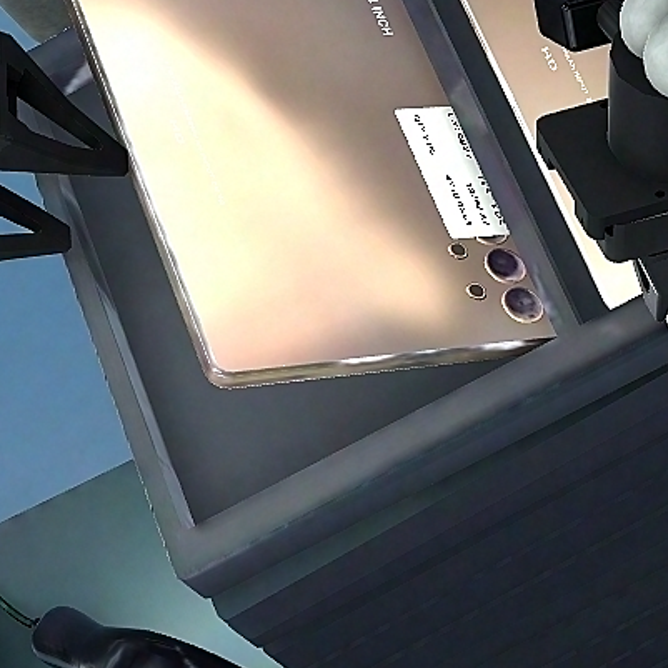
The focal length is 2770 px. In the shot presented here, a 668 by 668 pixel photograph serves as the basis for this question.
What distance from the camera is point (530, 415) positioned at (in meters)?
1.229

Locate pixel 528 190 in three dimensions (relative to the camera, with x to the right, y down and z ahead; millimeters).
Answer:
(90, -66, 1282)

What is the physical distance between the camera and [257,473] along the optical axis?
127.7 centimetres

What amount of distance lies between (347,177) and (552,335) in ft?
0.385

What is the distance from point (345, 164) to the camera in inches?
49.45

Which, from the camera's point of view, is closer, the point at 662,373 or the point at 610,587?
the point at 662,373

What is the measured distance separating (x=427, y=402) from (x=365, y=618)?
0.125 metres

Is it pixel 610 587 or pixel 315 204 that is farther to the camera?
pixel 610 587

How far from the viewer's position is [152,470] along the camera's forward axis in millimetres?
1273

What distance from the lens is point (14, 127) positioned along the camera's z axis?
1162mm

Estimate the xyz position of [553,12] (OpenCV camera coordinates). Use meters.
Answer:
(0.093, -0.137, 1.175)

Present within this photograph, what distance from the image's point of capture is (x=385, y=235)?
4.059ft

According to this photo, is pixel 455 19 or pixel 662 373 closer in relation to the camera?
pixel 662 373

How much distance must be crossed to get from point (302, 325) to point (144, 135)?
116 mm

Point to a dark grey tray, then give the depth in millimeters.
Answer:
[292,597], 1270 millimeters

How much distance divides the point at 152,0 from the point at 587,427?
28.1 centimetres

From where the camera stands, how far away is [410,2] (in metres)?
1.321

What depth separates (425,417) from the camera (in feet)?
4.042
